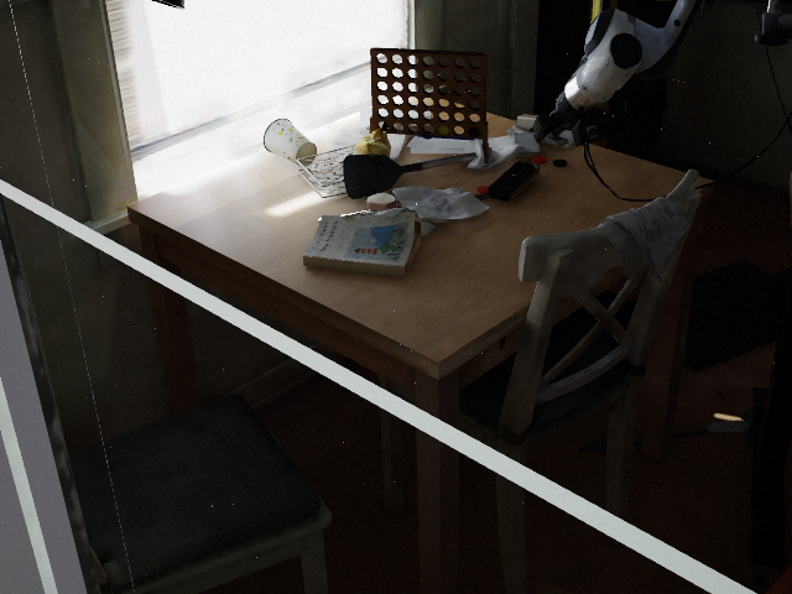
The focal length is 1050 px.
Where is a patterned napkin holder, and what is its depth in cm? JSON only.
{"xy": [319, 177], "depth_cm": 224.9}
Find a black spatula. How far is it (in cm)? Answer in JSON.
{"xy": [376, 178], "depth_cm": 223.0}
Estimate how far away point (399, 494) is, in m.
2.453
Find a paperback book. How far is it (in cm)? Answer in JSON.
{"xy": [345, 241], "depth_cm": 200.9}
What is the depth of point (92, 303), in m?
2.325
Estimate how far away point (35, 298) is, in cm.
221.2
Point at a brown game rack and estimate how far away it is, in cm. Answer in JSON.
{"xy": [483, 71], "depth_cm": 227.6}
